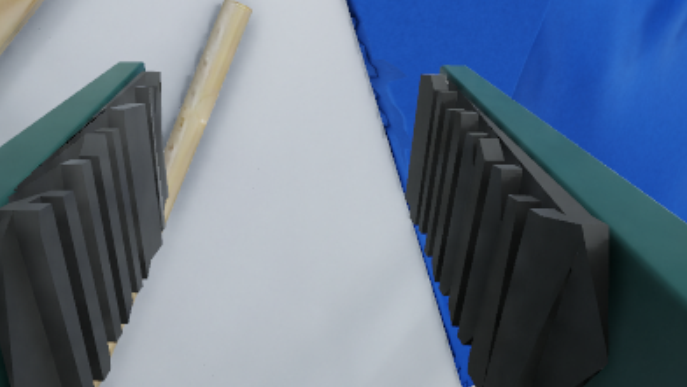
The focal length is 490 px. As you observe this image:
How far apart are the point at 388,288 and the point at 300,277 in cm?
6.1

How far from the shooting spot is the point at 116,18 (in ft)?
0.741

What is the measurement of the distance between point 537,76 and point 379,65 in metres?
0.104

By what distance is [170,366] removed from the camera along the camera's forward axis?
30.4 centimetres

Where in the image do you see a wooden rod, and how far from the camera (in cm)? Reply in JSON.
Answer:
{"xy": [184, 144], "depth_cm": 24.3}

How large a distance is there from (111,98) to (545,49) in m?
0.300

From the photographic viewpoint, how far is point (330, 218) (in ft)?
0.995

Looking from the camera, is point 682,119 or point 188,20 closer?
point 188,20

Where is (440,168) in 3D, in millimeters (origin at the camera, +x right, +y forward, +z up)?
(13, 67, 4)

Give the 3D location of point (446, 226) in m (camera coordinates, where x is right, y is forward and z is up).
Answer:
(0.013, 0.066, -0.004)

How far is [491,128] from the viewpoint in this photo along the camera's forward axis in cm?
5.7

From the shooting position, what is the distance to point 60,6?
21.6cm

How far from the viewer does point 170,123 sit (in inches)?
9.94

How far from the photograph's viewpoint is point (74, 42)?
223 millimetres

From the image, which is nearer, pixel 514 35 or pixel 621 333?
pixel 621 333

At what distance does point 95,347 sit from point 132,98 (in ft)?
0.103

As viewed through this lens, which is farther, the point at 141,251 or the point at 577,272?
the point at 141,251

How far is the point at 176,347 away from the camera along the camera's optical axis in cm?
30.0
